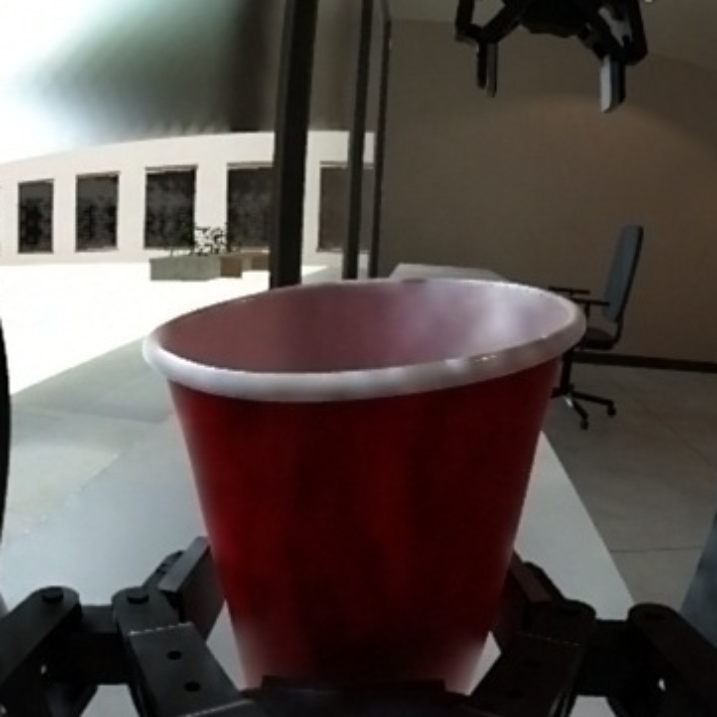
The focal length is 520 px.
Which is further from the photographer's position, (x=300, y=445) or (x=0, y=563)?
(x=0, y=563)

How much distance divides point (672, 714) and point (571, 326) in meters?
0.074

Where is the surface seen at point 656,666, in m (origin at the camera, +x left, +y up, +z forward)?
(-0.056, -0.058, 0.075)

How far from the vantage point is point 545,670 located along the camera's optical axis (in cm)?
6.8

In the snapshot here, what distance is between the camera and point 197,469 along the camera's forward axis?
3.59 inches

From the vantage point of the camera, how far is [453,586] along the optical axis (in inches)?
3.35

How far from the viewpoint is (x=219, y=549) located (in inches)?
3.62

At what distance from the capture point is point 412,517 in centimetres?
7.8

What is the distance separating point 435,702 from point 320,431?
47mm

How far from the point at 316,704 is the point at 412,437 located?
4.5 cm

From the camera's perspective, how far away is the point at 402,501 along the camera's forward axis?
76mm

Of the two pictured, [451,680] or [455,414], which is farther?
[451,680]

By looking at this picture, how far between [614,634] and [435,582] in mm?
47

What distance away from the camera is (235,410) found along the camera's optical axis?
0.075 meters

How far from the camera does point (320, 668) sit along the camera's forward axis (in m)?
0.086

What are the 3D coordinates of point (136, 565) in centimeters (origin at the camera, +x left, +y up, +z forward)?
(14.0, -12.7, 28.5)

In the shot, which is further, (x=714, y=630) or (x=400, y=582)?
(x=714, y=630)
